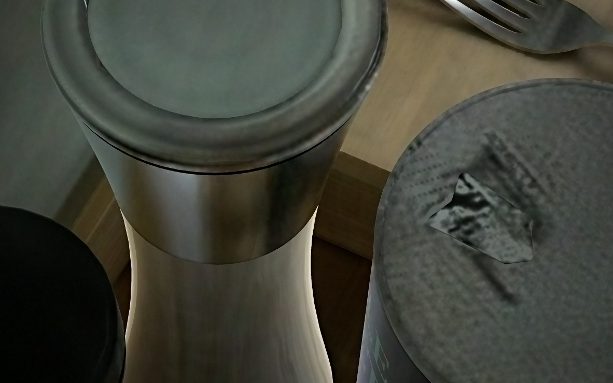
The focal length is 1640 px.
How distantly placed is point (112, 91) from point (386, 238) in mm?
74

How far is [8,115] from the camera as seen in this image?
401mm

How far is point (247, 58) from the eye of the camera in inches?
11.84

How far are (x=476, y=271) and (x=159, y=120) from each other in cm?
8.1

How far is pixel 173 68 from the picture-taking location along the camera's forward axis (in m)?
0.299

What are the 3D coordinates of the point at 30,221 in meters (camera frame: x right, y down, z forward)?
(-0.050, 0.005, 0.297)

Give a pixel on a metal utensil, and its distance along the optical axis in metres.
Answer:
(548, 25), 0.544 metres

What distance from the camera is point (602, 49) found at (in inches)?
21.38

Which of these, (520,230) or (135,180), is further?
(520,230)

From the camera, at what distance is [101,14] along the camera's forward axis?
0.304m

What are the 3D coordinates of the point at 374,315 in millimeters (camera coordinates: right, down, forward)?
(15, 27, 351)

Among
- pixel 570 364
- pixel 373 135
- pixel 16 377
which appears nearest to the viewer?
pixel 16 377

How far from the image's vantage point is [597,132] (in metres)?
0.354

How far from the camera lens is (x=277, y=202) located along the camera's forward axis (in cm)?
31.9

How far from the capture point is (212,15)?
12.02 inches

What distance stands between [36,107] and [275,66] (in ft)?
0.433

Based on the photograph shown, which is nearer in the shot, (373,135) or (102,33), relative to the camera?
(102,33)
